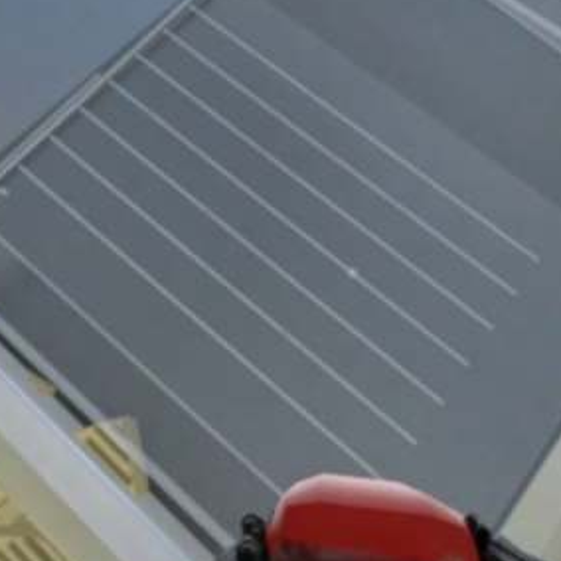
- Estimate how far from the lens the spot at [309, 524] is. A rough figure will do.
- about 6cm
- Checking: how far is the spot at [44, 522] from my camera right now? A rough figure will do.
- about 12cm
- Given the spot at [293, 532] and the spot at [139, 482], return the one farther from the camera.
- the spot at [139, 482]
